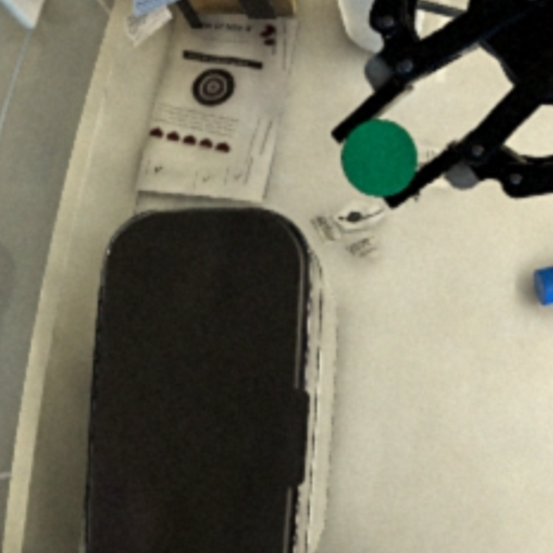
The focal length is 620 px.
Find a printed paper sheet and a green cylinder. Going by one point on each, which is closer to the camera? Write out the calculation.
Printed paper sheet: at (203, 110), depth ≈ 56.9 cm
Green cylinder: at (368, 144), depth ≈ 22.9 cm
Comparison: 22.9 < 56.9
Closer to the camera: green cylinder
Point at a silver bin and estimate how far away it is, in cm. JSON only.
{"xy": [184, 451], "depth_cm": 31.8}
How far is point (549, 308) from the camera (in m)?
0.487
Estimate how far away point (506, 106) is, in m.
0.206
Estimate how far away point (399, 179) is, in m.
0.229
